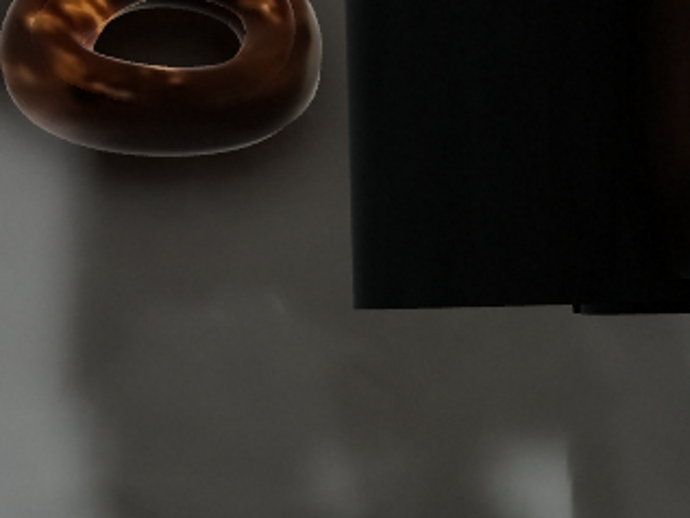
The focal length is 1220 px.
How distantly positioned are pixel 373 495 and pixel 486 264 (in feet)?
0.35

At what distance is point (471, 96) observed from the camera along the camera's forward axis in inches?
1.69

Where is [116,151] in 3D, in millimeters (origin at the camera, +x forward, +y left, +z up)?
(155, 29, 13)

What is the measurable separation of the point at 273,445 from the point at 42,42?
55mm

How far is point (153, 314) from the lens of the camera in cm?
14.8

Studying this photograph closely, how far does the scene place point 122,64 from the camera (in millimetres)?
151

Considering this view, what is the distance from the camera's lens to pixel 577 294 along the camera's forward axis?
0.141ft

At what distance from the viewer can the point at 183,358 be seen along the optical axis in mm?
147

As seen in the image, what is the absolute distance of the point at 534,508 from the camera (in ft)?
0.51

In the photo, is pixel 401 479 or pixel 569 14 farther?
pixel 401 479

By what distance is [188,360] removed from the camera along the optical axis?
0.15 metres

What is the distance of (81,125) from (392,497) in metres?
0.06

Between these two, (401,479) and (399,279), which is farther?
(401,479)

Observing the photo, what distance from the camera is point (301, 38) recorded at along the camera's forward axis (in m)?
0.17

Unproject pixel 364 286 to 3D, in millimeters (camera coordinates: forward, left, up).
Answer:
(46, -1, -1)

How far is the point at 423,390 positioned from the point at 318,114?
45mm
